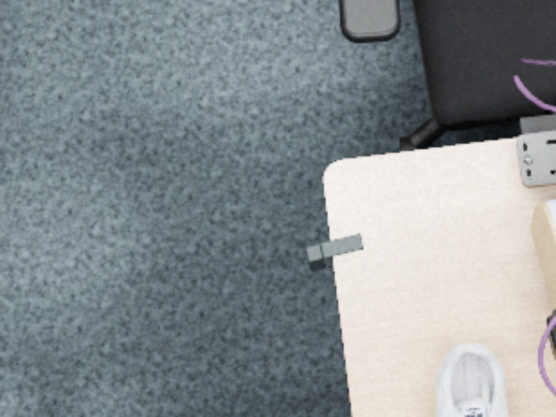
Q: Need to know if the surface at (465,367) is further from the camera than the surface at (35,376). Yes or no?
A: No.
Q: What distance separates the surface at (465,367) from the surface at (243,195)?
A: 2.7 feet.
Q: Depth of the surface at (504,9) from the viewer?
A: 10.4 feet.
